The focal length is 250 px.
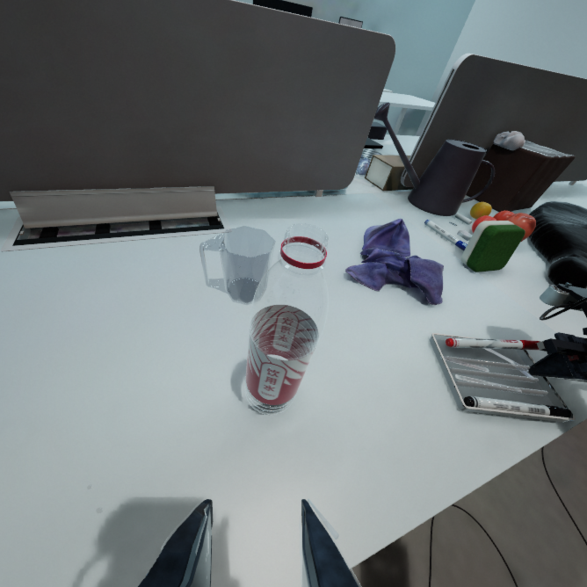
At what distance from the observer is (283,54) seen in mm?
512

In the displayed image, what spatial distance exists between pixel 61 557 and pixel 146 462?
8.0 centimetres

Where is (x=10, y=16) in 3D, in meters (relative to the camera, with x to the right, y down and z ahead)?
(-0.399, -0.387, 0.347)

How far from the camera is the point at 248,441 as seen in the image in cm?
27.0

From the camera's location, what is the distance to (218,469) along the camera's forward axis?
24.6 cm

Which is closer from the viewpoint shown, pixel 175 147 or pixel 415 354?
pixel 415 354

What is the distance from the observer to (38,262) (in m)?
0.40

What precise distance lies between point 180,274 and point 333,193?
0.56 metres

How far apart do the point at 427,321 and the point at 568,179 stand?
1.44 m

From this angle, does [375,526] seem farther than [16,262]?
No

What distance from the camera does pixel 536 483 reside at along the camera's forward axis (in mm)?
1020

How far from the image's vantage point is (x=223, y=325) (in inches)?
14.83

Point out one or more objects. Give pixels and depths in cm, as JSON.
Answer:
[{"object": "clear grey mug", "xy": [240, 261], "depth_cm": 34.3}, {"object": "hatch cover", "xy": [69, 206], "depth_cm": 48.2}, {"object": "marker tray", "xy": [479, 380], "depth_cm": 38.6}, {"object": "purple cloth", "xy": [377, 271], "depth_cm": 50.1}, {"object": "red marker", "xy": [519, 346], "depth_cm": 42.0}, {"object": "water bottle", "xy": [274, 344], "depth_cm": 19.2}]

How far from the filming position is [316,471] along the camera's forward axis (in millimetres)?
263

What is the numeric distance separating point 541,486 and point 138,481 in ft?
4.80

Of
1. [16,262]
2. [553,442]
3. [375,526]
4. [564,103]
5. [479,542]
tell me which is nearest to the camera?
[375,526]

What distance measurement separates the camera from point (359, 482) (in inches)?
10.39

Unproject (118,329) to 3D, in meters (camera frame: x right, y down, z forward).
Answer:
(-0.248, 0.051, 0.339)
